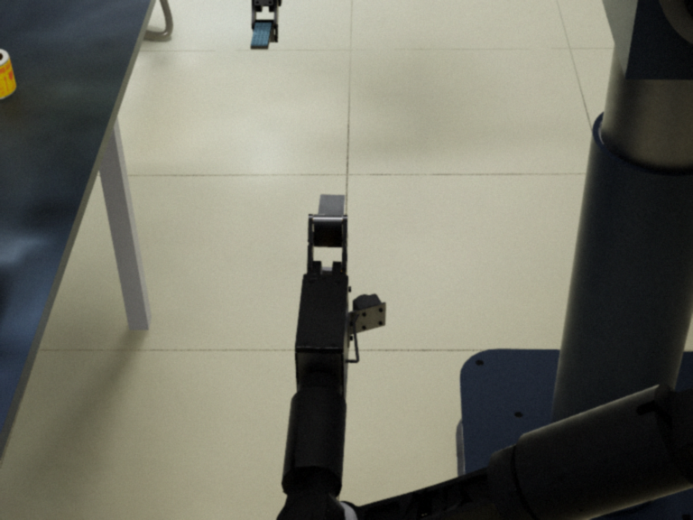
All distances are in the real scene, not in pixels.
* **straight-line distance pixel (623, 491) to pixel (674, 147):** 61 cm
* **distance camera to pixel (418, 511):** 85 cm
* **distance from camera to pixel (578, 248):** 139 cm
* **pixel (674, 147) camera range:** 123 cm
* **depth to pixel (595, 123):** 132 cm
